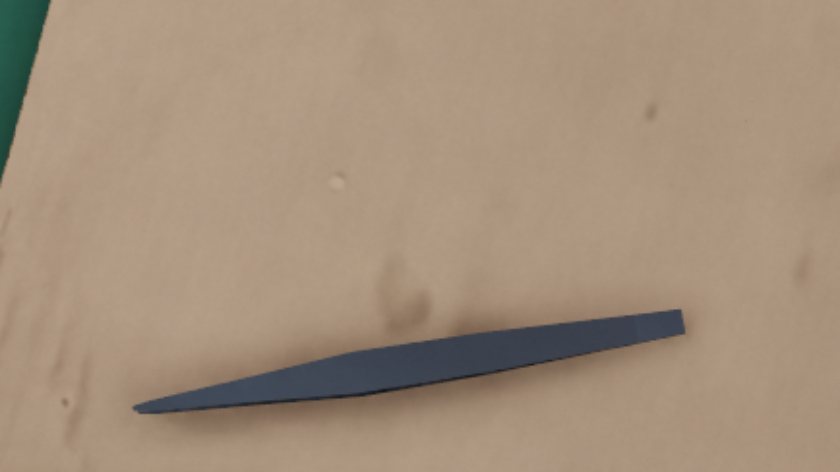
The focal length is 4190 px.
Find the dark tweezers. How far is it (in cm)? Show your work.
Pixel: (271, 385)
Edges: (131, 407), (684, 325)
Size in the image = √((684 − 131)² + (407 − 325)²) = 559 px
Physical size ≈ 11.8 cm
Distance = focal length × physical size ÷ size in the image = 4190 × 11.8 ÷ 559 = 88.4 cm
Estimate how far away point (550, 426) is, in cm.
88.7
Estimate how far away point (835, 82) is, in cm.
88.9
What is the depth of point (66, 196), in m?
0.913
